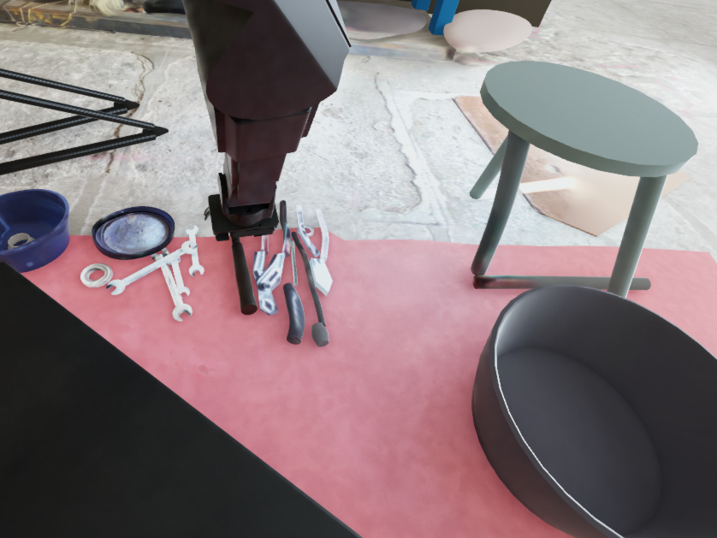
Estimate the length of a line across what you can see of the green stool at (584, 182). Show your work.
Real span ≈ 31.6 cm
Edge pixels: (482, 172), (662, 190)
Span in pixels = √((662 - 482)² + (190 - 172)²) = 181 px
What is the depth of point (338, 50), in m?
0.28
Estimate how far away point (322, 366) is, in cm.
59.3
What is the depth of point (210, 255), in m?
0.71
